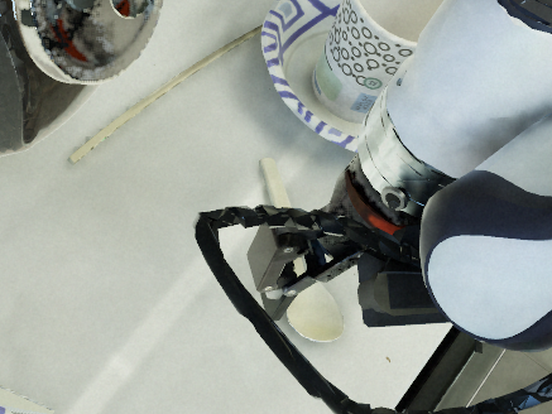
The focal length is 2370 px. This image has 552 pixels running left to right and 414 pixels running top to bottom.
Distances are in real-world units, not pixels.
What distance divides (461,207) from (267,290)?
0.273 m

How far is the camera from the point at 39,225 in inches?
59.81

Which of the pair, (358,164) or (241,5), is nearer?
(358,164)

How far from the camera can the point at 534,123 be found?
129.6 centimetres

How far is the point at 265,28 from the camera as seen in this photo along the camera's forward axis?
1.619m

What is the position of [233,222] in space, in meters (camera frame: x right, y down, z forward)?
(-0.024, 0.009, 1.314)

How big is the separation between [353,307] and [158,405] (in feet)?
0.535

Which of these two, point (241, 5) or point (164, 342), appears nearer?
point (164, 342)

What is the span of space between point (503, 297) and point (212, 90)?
458 mm

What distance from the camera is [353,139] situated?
62.75 inches

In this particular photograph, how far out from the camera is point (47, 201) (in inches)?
60.26

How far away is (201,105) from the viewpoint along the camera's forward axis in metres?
1.613

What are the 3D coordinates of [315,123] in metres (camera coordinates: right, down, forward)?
(0.026, -0.056, 1.590)

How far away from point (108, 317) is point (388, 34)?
10.23 inches

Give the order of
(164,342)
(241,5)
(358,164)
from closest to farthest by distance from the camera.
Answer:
(358,164), (164,342), (241,5)

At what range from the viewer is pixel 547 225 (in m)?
1.185

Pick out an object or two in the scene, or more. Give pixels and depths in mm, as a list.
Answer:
- silver jar lid [71,6]: 1414 mm

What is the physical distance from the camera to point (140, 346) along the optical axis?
149.7 centimetres
